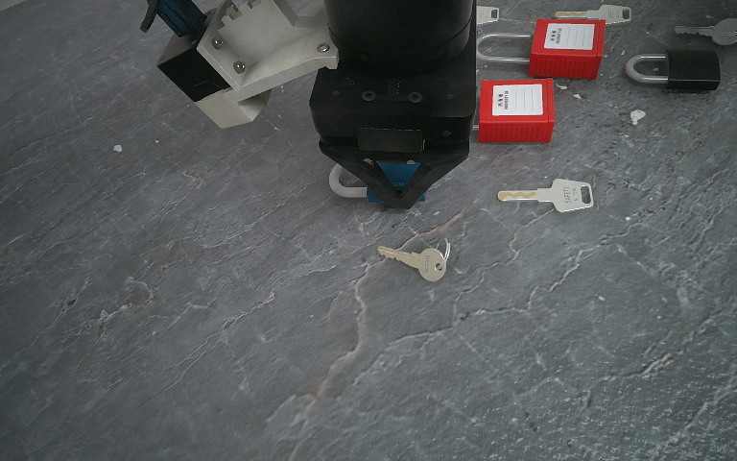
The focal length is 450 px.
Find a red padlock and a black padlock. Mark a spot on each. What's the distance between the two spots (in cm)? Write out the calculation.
Red padlock: pixel (535, 109), depth ≈ 28.0 cm
Black padlock: pixel (706, 60), depth ≈ 28.4 cm
Difference across the image ≈ 11.3 cm
Depth difference = 28.4 − 28.0 = 0.4 cm
Total distance = √(difference across the image² + depth difference²) = √(11.3² + 0.4²) = 11.3 cm
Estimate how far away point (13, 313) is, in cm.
30.0
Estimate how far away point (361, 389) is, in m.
0.232
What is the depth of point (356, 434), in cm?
22.1
